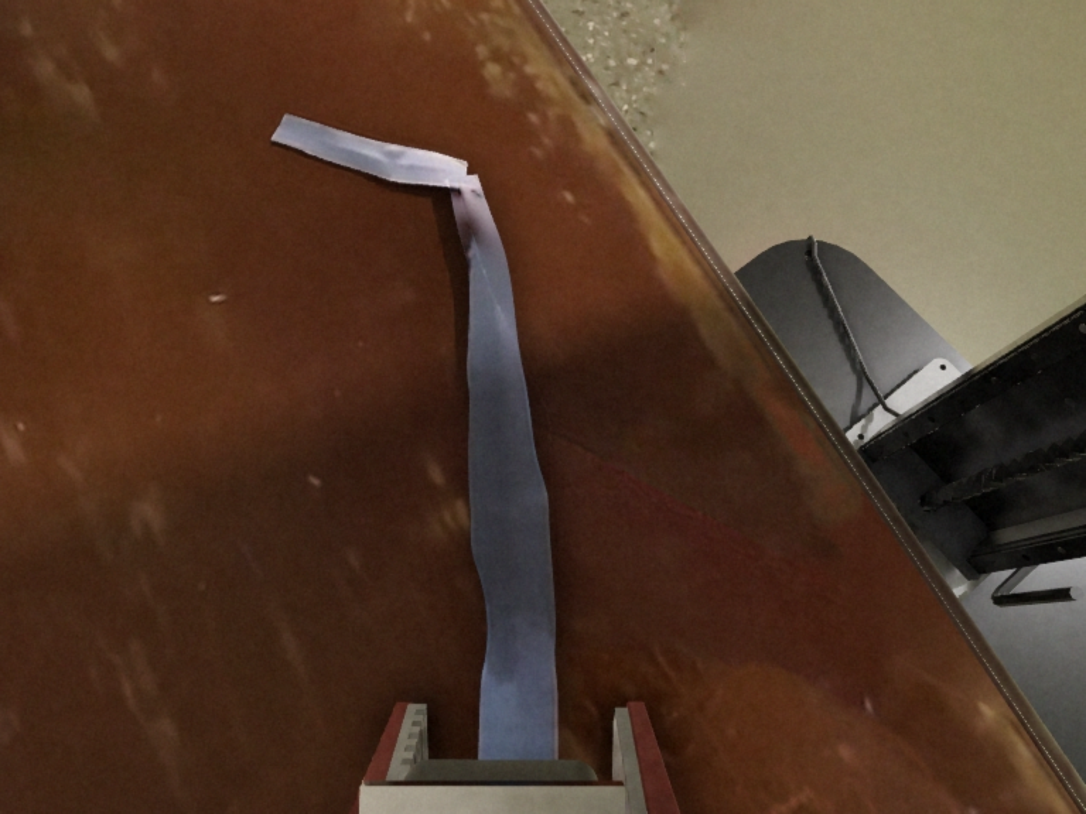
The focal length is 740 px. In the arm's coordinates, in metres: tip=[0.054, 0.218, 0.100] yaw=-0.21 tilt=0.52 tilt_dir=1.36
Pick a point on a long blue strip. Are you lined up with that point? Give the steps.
Long blue strip: at (506, 554)
Where the gripper would land: (521, 737)
Error right in the image ~ -0.003 m
Error up in the image ~ 0.042 m
Image right, in the arm's axes = (cos(yaw), sin(yaw)) = (cos(-0.21), sin(-0.21)) = (0.978, -0.208)
Image up, in the arm's axes = (-sin(yaw), cos(yaw)) = (0.208, 0.978)
Move = error right * image right + error up * image up = -0.003 * (0.978, -0.208) + 0.042 * (0.208, 0.978) = (0.006, 0.042) m
Goal = tip + move = (0.054, 0.218) + (0.006, 0.042) = (0.060, 0.260) m
Length of the move = sqrt(0.006**2 + 0.042**2) = 0.042 m
Lined up (within 0.02 m)? 0.042 >= 0.02, so no
